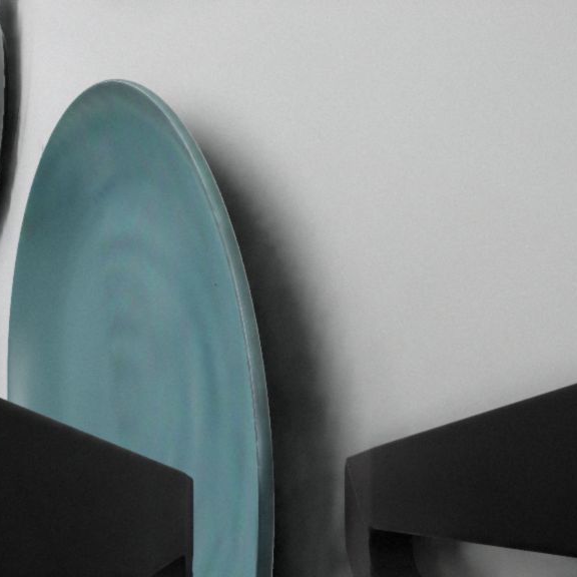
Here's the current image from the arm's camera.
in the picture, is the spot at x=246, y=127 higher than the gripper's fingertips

Yes.

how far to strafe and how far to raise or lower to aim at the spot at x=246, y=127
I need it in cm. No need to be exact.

Left 0 centimeters; up 7 centimeters.

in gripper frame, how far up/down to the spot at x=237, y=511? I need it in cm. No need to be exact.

Down 1 centimeter.

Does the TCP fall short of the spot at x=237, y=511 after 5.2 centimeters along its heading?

No.

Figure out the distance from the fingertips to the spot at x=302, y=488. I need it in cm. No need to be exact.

~2 centimeters.

